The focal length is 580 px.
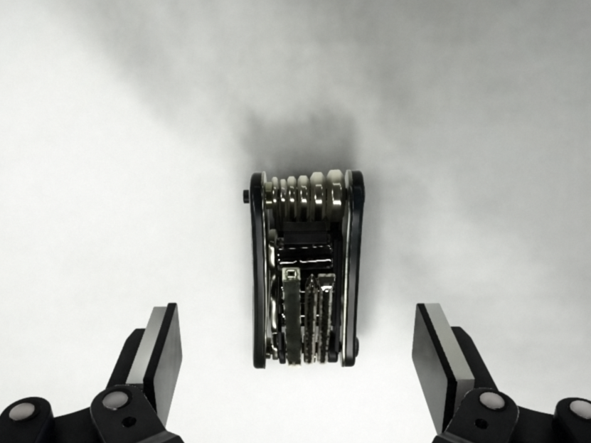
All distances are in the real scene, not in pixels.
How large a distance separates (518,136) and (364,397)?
13.9 centimetres

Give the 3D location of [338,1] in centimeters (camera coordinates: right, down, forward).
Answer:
(1.6, -8.0, 20.9)

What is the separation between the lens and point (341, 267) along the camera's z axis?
8.91 inches

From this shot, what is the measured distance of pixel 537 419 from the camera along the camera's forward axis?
0.14 m

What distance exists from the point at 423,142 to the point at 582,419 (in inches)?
4.97

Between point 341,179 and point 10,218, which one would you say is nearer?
point 341,179

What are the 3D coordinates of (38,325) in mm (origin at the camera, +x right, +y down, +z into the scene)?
(-116, 47, 260)

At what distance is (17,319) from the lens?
0.850ft

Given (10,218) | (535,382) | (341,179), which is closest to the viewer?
(341,179)

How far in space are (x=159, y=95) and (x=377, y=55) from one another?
3.31 inches

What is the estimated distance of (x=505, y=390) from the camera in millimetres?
280

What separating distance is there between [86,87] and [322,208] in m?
0.10

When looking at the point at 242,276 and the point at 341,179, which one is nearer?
the point at 341,179

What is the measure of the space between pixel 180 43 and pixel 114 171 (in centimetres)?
5.8

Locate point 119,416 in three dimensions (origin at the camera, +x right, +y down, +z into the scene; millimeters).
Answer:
(-39, 43, 130)

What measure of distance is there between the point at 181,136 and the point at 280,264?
0.211 ft

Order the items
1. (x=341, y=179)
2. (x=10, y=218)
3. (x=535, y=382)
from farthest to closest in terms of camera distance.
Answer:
(x=535, y=382)
(x=10, y=218)
(x=341, y=179)

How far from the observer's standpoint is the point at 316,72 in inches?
8.62

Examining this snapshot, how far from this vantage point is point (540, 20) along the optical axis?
21.4 centimetres

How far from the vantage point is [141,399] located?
0.14 meters

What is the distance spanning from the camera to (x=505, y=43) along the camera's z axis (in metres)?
0.22

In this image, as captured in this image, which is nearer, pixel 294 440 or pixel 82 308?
pixel 82 308

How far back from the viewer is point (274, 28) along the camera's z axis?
0.697 ft
